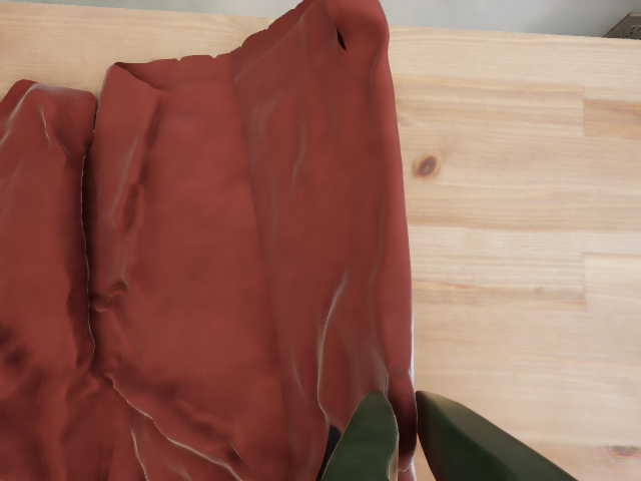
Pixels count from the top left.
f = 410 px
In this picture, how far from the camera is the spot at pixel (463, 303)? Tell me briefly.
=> Around 31.0 cm.
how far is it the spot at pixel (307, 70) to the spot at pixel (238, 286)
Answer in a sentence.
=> It comes to 13.2 cm.
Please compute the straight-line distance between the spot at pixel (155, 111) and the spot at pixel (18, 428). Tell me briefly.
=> Straight line: 22.8 cm.
